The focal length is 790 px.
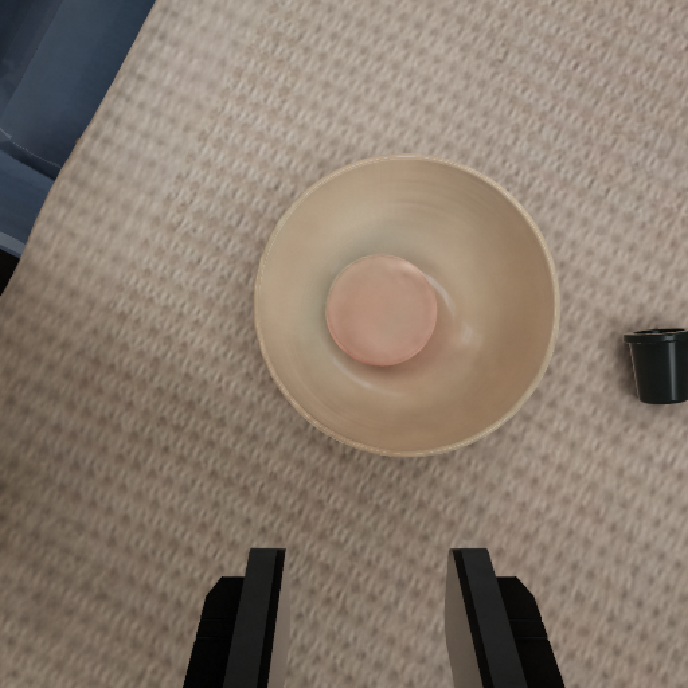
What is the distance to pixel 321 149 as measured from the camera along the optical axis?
365 mm

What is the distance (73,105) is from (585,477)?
42.9cm

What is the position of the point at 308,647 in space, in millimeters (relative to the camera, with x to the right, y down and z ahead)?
(-15, 131, 342)

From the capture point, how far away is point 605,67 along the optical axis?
14.47 inches

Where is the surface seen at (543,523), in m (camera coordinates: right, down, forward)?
(0.088, 0.079, 0.347)

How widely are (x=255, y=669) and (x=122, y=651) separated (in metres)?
0.252

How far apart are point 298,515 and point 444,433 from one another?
0.267 feet

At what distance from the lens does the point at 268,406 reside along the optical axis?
0.354 metres

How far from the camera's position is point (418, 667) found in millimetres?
341

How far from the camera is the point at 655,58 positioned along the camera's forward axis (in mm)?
368

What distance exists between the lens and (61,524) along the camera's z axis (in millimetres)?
348

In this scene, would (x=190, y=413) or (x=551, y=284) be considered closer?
(x=551, y=284)

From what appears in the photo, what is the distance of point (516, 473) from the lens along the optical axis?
34.9cm

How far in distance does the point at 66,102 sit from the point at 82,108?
0.012 metres

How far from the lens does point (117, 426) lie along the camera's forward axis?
0.353m

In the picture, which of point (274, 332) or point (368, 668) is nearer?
point (274, 332)

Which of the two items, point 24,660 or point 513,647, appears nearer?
point 513,647
